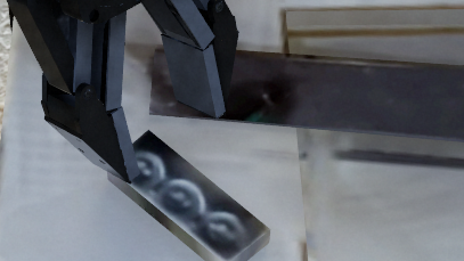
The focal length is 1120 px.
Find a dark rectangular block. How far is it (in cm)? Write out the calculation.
Pixel: (192, 213)
Opposite edges: (168, 231), (210, 180)
Apparent size = √((210 - 168)² + (231 - 180)²) = 66 px
Actual size ≈ 3.0 cm
Depth = focal length · actual size / apparent size = 1120 · 3.0 / 66 = 50.9 cm
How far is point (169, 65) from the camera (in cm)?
51.1
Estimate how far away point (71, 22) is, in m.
0.441
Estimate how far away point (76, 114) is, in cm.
45.2
